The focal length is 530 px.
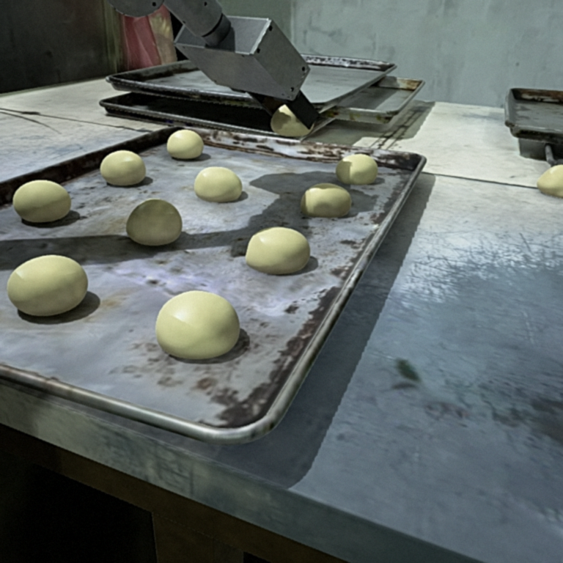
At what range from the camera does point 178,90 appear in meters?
0.98

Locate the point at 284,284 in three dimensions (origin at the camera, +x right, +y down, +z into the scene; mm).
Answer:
(3, 3, 471)

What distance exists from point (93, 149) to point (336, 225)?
0.48 metres

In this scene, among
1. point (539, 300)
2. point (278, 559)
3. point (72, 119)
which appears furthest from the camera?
point (72, 119)

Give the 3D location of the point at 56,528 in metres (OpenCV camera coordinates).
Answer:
(-0.495, 0.545, 1.169)

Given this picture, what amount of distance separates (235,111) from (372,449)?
992mm

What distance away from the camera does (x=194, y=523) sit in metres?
0.40

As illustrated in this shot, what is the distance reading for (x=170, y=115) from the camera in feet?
3.34

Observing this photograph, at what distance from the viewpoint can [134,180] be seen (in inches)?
27.75

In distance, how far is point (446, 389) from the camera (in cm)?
36.3

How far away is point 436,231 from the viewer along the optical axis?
620mm

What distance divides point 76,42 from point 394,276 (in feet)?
4.47

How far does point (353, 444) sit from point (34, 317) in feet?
0.88

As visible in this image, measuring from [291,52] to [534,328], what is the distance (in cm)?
38.6

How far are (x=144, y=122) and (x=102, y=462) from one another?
2.811 ft

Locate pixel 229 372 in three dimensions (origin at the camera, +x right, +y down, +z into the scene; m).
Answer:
(-0.035, 0.062, 0.358)

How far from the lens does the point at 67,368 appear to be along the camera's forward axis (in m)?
0.36

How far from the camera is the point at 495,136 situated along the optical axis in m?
1.06

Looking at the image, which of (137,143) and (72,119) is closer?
(137,143)

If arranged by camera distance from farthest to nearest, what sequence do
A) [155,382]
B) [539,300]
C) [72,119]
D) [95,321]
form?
[72,119], [539,300], [95,321], [155,382]

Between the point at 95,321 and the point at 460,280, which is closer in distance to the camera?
the point at 95,321

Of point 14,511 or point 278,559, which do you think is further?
point 14,511

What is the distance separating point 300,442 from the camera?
31.4cm
